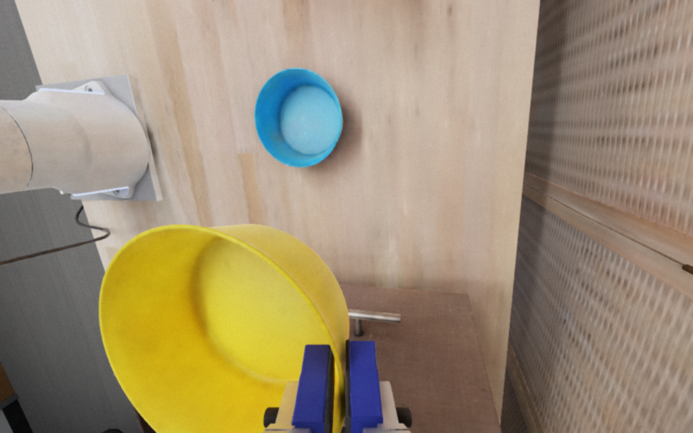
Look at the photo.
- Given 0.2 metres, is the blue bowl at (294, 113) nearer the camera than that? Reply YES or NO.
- NO
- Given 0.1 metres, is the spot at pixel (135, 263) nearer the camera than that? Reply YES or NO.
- NO
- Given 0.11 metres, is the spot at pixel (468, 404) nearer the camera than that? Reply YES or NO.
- NO
